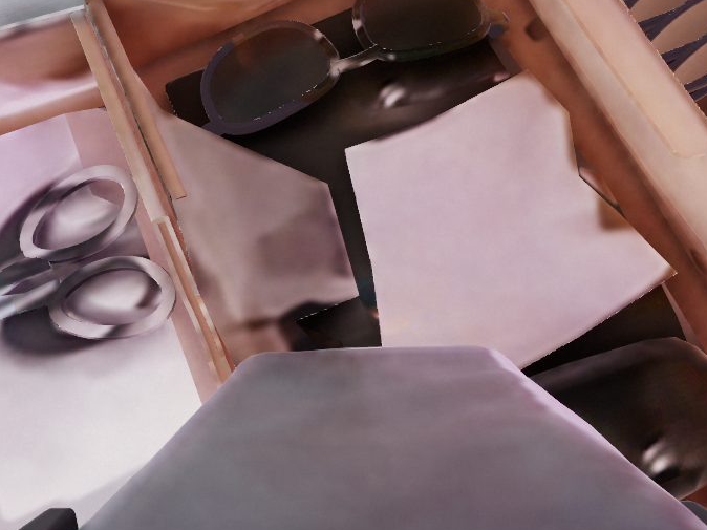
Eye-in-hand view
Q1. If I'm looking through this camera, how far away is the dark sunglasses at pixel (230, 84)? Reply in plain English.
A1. The dark sunglasses at pixel (230, 84) sits about 36.2cm away.

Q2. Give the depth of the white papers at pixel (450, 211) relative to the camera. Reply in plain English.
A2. The camera is 33.4cm from the white papers at pixel (450, 211).

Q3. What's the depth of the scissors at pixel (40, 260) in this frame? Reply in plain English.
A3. Close to 31.9cm.

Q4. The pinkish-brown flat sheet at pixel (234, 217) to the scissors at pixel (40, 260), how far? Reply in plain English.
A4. The distance is about 7.1cm.

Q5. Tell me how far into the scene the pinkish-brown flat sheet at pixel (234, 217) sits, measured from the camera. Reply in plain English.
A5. About 31.6cm.

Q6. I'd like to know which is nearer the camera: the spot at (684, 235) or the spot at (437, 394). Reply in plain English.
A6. That's the spot at (437, 394).

